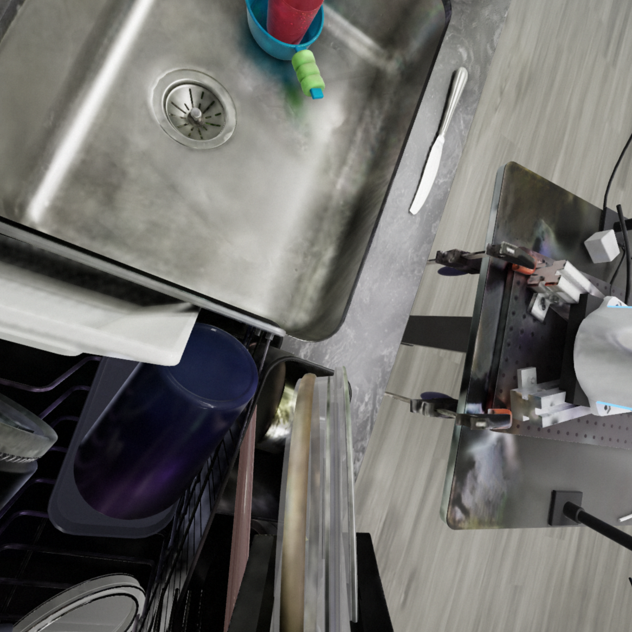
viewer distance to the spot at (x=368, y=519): 139.4cm
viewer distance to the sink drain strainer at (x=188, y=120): 47.7cm
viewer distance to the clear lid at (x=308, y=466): 7.0cm
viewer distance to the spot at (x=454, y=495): 49.0cm
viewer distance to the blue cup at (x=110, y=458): 17.1cm
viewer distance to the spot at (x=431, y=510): 150.9cm
